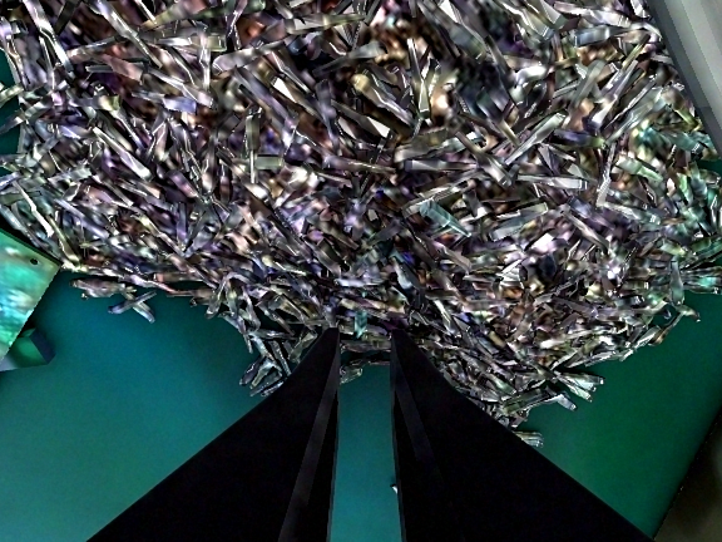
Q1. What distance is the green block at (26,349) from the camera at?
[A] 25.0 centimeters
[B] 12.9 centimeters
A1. B

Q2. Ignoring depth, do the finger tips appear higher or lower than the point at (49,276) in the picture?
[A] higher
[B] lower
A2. B

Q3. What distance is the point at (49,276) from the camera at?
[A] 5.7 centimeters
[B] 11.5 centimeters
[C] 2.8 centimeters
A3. B

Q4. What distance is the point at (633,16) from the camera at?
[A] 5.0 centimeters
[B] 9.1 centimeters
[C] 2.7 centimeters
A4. B

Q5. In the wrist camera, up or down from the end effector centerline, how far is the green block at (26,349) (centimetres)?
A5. 0.8 centimeters down

